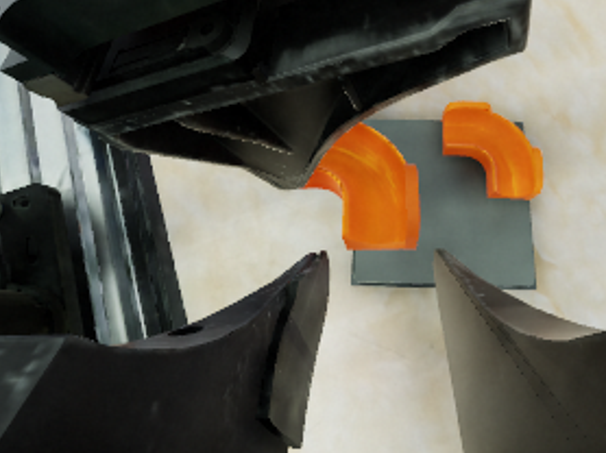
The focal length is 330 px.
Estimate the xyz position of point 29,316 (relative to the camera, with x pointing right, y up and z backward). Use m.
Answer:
(-0.142, -0.050, -0.242)

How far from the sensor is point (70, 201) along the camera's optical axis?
310 mm

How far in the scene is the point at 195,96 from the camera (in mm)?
77

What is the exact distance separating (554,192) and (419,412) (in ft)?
0.608

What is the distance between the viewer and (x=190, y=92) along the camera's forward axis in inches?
2.96

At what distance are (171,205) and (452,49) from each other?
0.261 m

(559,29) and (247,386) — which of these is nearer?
(247,386)

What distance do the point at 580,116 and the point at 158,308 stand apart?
0.363 meters

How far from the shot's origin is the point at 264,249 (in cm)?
26.3

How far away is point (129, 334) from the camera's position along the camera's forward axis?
27.7 cm

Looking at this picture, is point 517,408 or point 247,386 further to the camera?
point 247,386

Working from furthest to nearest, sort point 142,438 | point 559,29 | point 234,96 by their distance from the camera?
point 559,29 > point 234,96 > point 142,438

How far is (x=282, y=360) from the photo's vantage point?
0.098 m

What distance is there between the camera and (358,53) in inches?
2.28

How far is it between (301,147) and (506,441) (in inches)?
4.05

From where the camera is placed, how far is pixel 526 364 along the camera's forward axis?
2.06 inches

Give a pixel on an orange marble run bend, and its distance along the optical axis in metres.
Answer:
(495, 133), 0.211 metres

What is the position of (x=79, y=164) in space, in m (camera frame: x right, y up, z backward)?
(-0.164, 0.052, -0.328)
